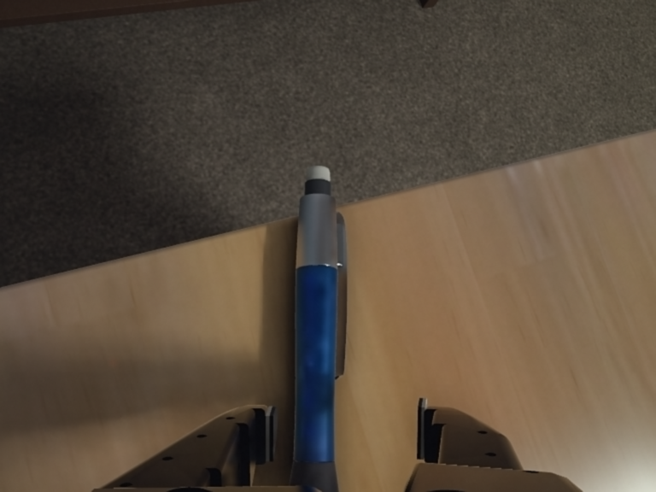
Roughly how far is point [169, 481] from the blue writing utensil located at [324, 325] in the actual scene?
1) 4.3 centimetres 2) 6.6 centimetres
2
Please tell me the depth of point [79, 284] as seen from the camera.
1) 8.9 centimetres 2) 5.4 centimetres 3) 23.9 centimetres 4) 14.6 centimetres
4
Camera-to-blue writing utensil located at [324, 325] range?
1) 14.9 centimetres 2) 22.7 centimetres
1
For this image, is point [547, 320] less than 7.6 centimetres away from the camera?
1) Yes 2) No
2
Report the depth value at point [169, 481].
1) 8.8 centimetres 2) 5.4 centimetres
1
